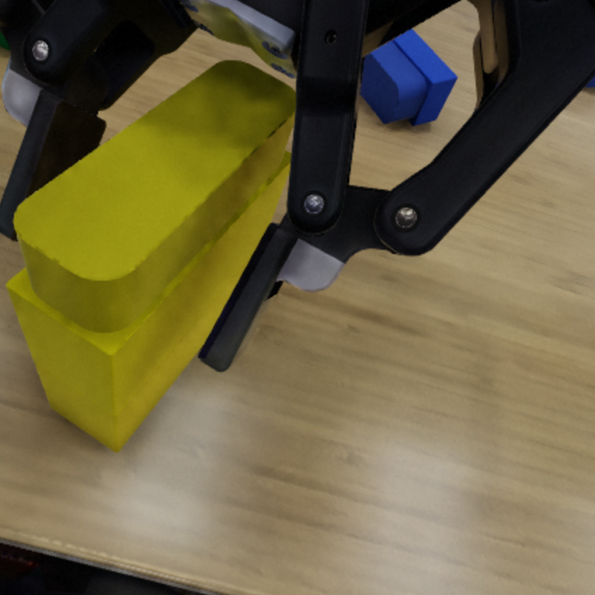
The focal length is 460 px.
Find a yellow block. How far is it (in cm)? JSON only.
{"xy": [105, 322], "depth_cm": 10.3}
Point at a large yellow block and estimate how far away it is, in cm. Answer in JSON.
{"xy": [84, 410], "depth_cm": 15.0}
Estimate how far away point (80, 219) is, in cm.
9.6
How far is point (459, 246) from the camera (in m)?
0.264
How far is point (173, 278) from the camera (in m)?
0.118
